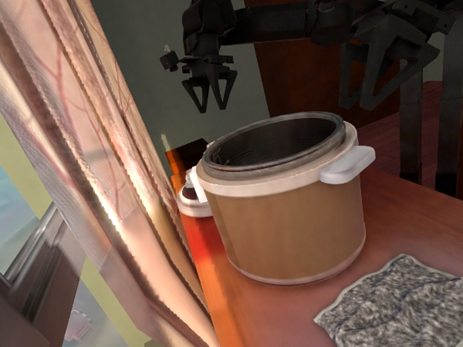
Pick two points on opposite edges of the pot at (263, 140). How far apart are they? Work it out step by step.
Physical size ≈ 22.9 cm
Opposite edges: (203, 159), (343, 124)
Size in pixels = √((343 - 203)² + (159 - 124)²) = 144 px
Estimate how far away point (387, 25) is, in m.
0.27
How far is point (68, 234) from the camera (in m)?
0.50
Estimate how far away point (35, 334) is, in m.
0.31
